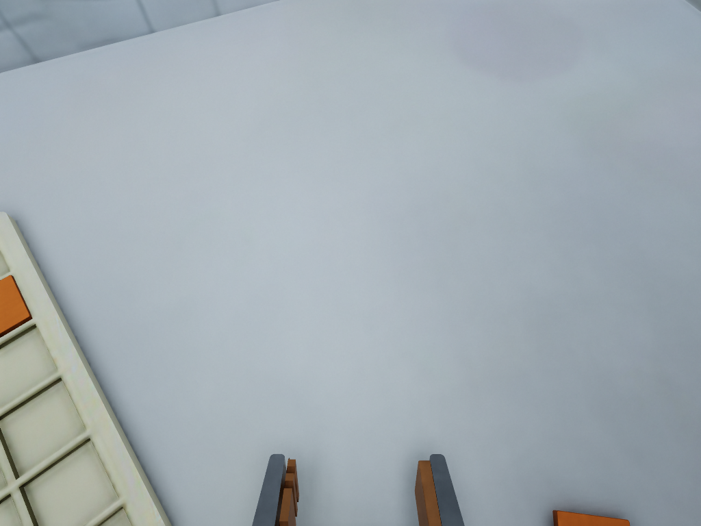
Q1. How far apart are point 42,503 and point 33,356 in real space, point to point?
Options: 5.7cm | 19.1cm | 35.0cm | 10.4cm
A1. 5.7cm

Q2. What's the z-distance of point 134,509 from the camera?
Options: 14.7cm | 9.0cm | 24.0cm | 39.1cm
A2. 14.7cm

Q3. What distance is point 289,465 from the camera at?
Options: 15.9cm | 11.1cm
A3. 11.1cm

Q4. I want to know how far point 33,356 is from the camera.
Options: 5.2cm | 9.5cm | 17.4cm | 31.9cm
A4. 17.4cm

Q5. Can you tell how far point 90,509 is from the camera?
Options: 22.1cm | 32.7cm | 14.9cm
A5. 14.9cm

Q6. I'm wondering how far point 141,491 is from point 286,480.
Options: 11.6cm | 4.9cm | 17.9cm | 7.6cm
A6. 7.6cm

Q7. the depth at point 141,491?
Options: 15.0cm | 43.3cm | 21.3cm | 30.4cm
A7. 15.0cm

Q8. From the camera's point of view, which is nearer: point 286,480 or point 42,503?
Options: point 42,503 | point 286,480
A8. point 286,480

